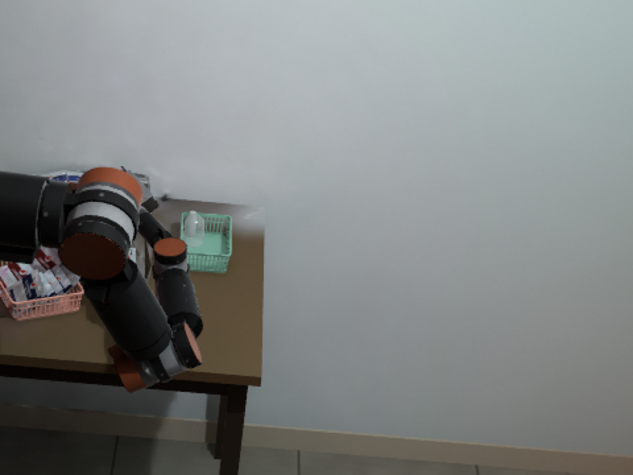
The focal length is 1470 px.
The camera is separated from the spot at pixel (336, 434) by 4.1 m.
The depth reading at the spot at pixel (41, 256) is 3.3 m.
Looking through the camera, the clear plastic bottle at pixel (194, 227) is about 3.5 m away.
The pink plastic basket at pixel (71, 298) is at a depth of 3.2 m.
